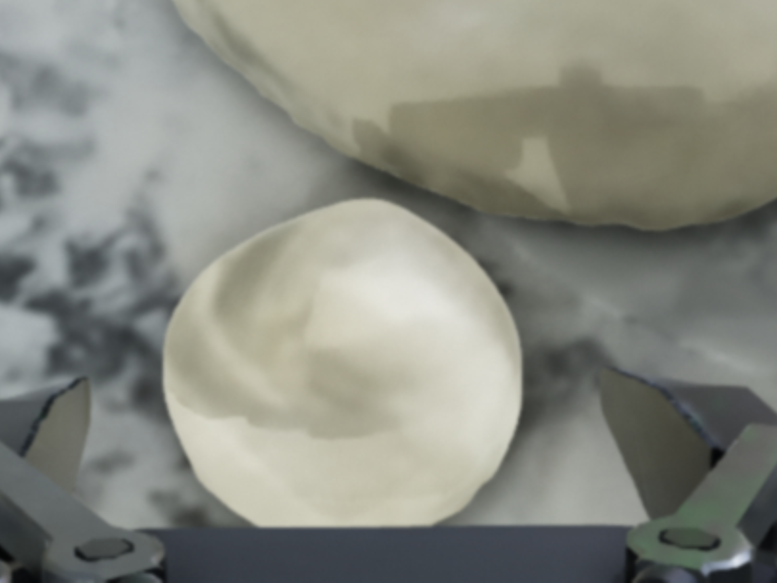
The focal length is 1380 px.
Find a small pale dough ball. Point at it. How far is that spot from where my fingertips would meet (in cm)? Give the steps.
Where the fingertips would meet: at (343, 382), depth ~ 23.5 cm
Small pale dough ball: at (361, 303), depth ~ 22.4 cm
Forward = object depth - fingertip depth = 22.4 - 23.5 = -1.1 cm
Right of the fingertips ~ 0.2 cm
Down from the fingertips ~ -1.4 cm
Distance = sqrt(forward**2 + right**2 + down**2) = sqrt((-1.1)**2 + 0.2**2 + (-1.4)**2) = 1.8 cm
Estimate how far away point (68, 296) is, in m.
0.264
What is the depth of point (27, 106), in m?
0.284
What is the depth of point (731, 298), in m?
0.261
